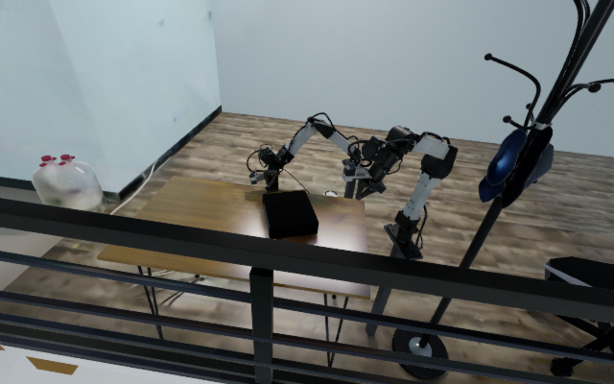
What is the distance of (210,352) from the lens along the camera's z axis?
1.146 meters

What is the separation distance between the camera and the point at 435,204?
283.7 centimetres

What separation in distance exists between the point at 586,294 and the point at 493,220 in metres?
0.351

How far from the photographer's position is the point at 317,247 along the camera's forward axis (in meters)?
0.851

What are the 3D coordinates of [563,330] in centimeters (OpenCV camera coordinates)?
(158.1, 85.4, 182.1)

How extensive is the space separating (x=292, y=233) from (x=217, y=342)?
33.28 inches

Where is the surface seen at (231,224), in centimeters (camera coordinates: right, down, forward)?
(-33.4, 14.3, 131.3)

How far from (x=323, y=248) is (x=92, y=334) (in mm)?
1039

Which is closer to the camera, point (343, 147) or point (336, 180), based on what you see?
point (343, 147)

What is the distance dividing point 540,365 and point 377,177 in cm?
160.9

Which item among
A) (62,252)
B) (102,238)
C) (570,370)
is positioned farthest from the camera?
(62,252)

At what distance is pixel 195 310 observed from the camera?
5.759 feet

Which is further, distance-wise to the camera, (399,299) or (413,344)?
(399,299)

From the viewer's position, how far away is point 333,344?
103.0cm

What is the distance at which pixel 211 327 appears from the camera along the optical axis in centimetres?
104.8

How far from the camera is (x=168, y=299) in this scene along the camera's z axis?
1.805 metres

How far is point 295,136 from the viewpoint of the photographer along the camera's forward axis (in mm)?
1510
